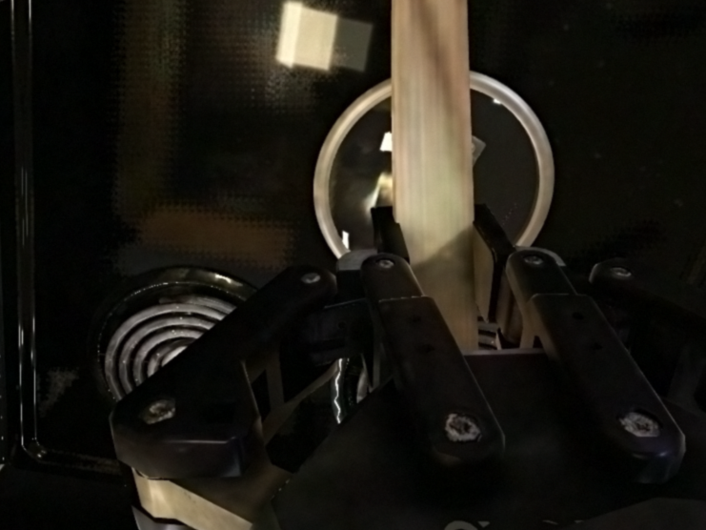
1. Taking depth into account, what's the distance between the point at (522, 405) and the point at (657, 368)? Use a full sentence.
The distance of the point at (522, 405) from the point at (657, 368) is about 58mm.
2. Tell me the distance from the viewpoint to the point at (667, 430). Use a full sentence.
Relative to the camera, the point at (667, 430) sits at a depth of 76mm.
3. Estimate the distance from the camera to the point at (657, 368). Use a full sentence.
The scene depth at the point at (657, 368) is 128mm.
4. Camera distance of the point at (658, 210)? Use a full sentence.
From where the picture was taken, the point at (658, 210) is about 410mm away.
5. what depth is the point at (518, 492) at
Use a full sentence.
Relative to the camera, the point at (518, 492) sits at a depth of 75mm.
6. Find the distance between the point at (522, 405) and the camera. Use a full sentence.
The range from the camera to the point at (522, 405) is 90mm.
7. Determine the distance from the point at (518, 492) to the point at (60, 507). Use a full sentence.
A string stretched from the point at (518, 492) to the point at (60, 507) would measure 596mm.
